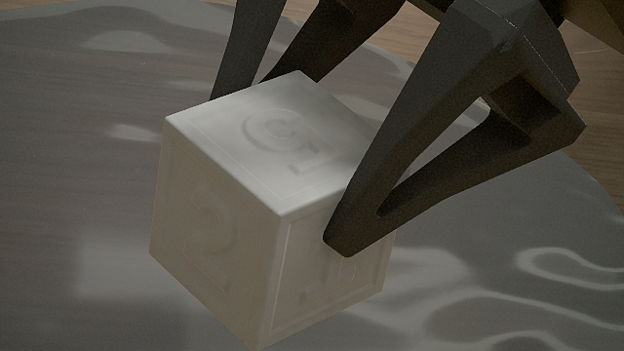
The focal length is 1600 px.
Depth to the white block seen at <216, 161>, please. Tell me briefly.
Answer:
Close to 43.7 cm.
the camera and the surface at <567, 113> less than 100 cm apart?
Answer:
yes
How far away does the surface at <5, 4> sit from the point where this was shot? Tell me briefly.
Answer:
Approximately 68.8 cm.
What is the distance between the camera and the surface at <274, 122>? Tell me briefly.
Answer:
The depth is 45.6 cm.
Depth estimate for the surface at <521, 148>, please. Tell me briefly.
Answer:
That's 45.3 cm.
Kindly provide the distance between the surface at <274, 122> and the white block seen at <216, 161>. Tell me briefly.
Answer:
My estimate is 2.7 cm.
